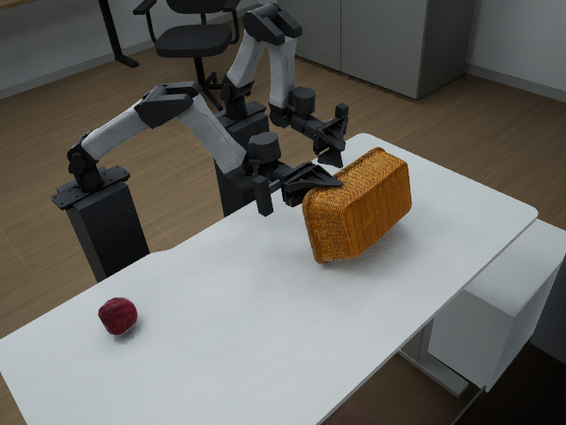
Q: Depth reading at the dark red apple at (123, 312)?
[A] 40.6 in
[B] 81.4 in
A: A
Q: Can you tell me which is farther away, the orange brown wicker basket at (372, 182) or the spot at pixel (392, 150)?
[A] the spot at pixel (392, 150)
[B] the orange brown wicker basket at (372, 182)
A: A
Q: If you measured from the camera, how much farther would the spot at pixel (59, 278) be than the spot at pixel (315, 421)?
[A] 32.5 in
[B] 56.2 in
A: B
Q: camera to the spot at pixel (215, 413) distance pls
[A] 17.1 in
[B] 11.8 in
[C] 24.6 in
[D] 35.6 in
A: D
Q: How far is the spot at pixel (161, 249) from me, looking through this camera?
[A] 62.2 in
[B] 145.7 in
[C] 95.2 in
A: C
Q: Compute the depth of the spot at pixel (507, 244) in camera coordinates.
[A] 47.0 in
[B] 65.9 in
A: A
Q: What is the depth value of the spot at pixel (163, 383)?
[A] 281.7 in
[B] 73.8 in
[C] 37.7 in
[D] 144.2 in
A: C
